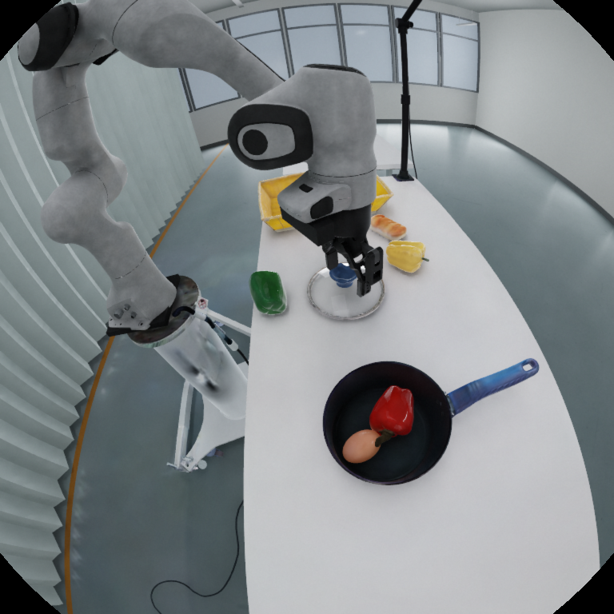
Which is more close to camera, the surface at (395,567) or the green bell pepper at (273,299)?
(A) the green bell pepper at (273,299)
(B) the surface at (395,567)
(B)
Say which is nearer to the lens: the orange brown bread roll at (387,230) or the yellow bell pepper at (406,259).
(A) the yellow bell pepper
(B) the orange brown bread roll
(A)
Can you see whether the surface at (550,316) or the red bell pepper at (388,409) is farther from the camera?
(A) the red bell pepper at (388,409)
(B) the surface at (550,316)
(B)
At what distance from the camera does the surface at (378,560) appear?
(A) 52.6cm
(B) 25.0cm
(B)
